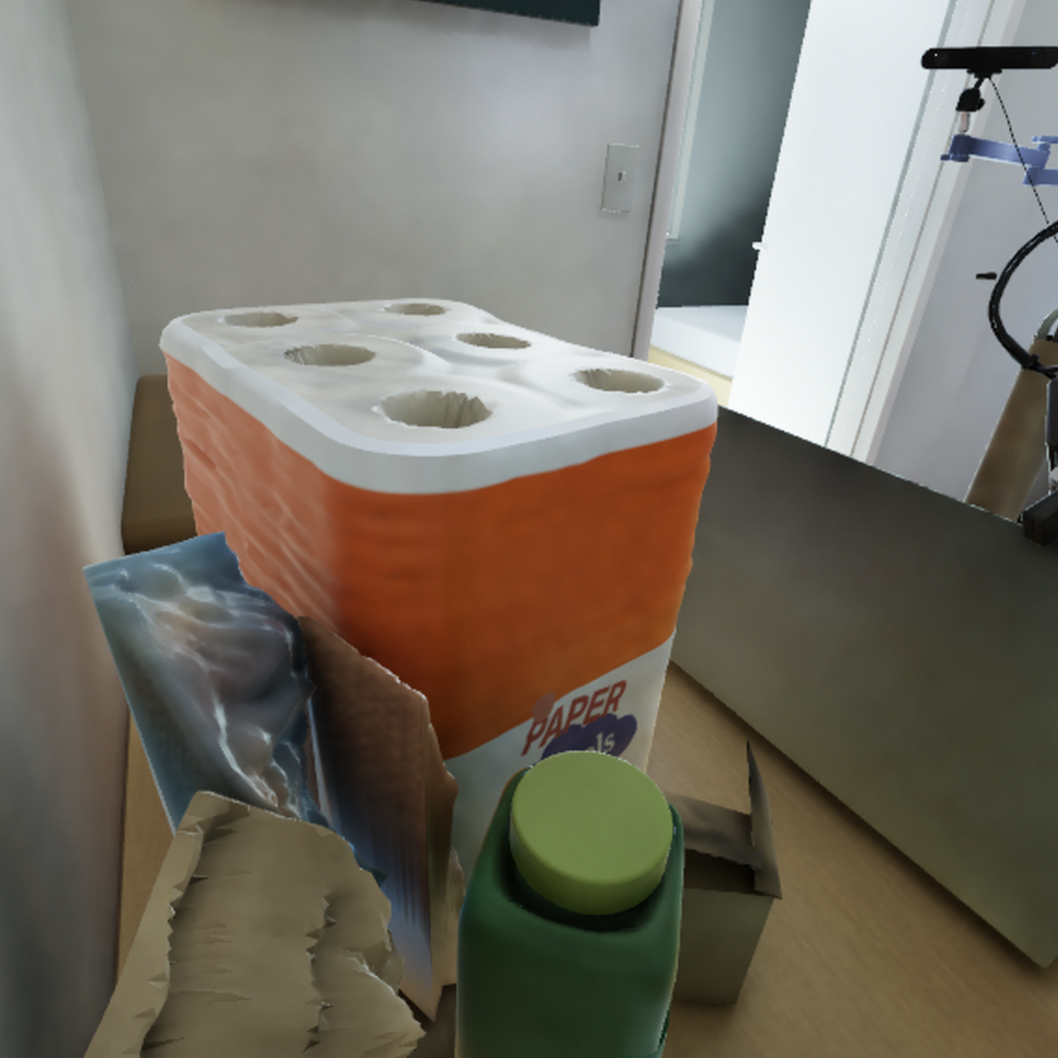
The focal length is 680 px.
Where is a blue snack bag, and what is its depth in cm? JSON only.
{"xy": [211, 651], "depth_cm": 24.8}
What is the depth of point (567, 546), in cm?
30.8
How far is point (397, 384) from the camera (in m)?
0.320
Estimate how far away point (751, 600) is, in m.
0.531
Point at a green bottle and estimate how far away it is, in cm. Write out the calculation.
Location: (615, 904)
Opposite edges: (458, 934), (679, 939)
Apparent size = sqrt((679 - 458)^2 + (939 - 934)^2) = 221 px
Real size: about 7.4 cm
Distance = focal length * real size / apparent size = 680 * 7.4 / 221 = 22.8 cm
